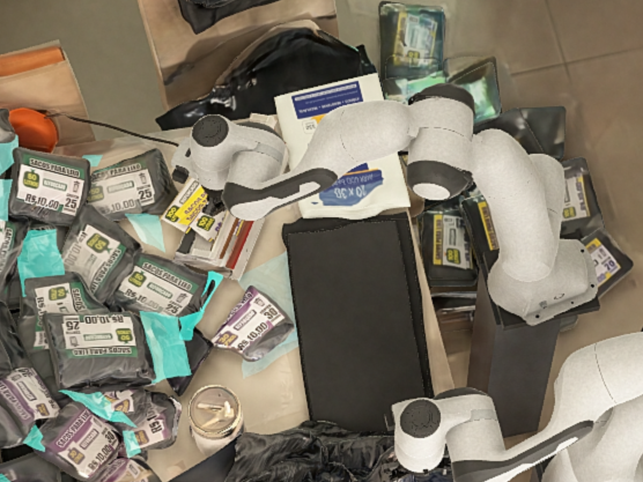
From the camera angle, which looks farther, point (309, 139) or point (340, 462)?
point (309, 139)

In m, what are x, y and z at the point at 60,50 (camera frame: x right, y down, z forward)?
(-0.540, -0.395, 4.529)

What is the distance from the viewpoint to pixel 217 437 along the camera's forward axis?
4.134m

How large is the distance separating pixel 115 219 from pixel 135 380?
15.42 inches

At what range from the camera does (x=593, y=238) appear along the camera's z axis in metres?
5.307

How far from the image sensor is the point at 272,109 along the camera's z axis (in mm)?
4869

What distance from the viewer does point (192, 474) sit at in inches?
166.82

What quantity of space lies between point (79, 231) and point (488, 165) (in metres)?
0.988

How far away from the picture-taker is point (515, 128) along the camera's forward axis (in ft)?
17.782

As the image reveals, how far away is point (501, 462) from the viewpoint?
3.716 metres

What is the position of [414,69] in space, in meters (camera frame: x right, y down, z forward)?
(0.234, -0.431, 5.501)

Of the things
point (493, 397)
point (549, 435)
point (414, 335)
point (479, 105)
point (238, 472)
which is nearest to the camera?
point (549, 435)

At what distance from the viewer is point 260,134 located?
13.523ft

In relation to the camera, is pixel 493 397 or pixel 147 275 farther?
pixel 493 397

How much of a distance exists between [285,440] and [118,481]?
1.151ft

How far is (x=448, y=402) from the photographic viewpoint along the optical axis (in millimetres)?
3750

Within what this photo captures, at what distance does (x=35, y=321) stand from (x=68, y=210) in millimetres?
262
